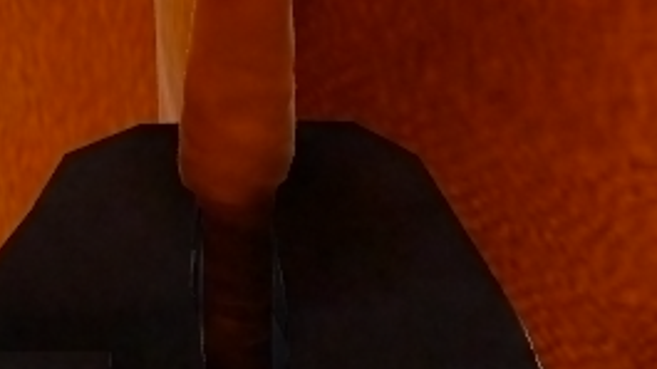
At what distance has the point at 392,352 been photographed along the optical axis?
10.8 centimetres

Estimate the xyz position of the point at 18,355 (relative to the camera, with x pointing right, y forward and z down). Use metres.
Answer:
(-0.020, 0.107, 0.011)

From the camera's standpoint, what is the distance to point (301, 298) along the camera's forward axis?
114 mm

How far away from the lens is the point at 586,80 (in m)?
0.179

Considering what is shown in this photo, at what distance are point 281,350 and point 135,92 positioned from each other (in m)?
0.116

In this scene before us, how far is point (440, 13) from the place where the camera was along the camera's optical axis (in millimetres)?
190

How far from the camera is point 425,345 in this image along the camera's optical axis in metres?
0.109

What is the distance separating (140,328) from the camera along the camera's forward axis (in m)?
0.113

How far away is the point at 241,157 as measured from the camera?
0.128 meters

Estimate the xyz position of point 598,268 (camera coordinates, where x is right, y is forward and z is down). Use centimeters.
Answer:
(3.0, 18.8, 0.9)

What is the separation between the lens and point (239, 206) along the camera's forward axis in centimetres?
12.9

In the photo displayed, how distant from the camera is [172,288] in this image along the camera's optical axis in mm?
117

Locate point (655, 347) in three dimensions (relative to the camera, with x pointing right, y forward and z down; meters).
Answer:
(0.036, 0.187, 0.018)
